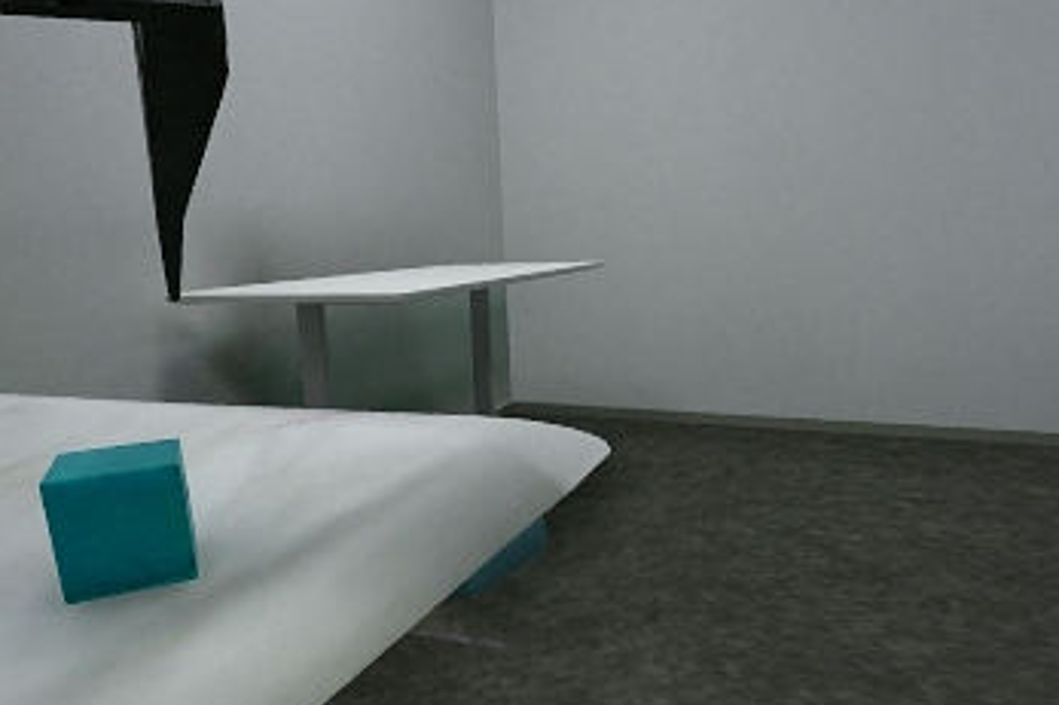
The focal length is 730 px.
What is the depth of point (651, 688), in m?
1.379
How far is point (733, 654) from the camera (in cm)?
147.7
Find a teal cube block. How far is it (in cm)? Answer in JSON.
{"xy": [126, 489], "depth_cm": 23.7}
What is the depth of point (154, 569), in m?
0.246
